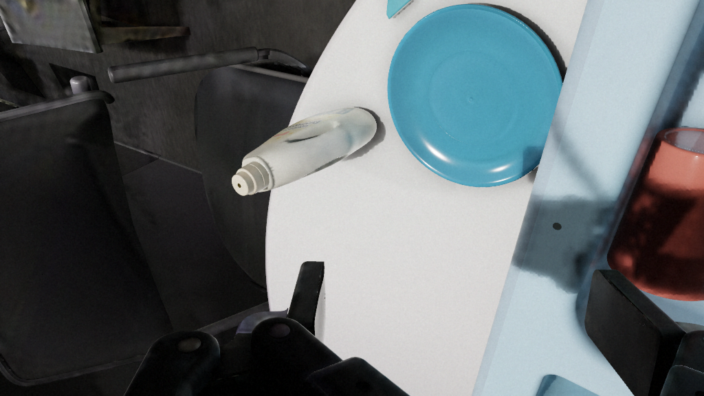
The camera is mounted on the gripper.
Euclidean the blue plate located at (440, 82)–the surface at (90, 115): 57cm
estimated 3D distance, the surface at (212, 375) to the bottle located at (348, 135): 21cm
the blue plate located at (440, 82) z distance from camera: 28cm
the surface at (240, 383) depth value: 11cm
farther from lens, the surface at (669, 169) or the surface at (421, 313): The surface at (421, 313)
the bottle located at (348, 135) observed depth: 30cm
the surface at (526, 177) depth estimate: 28cm
